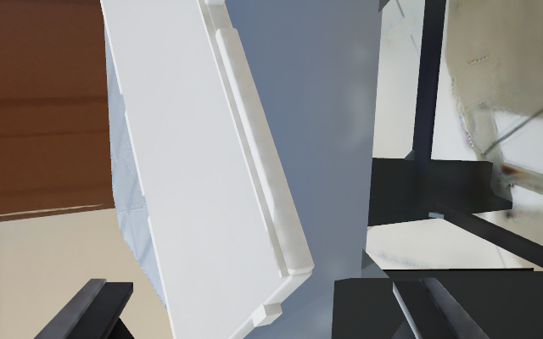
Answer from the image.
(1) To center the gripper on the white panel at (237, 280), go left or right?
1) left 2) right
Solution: 1
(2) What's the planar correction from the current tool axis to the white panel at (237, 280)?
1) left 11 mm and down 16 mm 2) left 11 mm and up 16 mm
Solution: 1
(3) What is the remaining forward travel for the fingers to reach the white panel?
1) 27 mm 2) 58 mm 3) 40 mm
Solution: 2
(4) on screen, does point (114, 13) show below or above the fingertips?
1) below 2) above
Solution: 2
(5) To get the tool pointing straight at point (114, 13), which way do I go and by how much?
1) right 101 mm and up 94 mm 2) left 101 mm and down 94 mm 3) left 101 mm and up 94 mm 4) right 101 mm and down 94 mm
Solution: 3
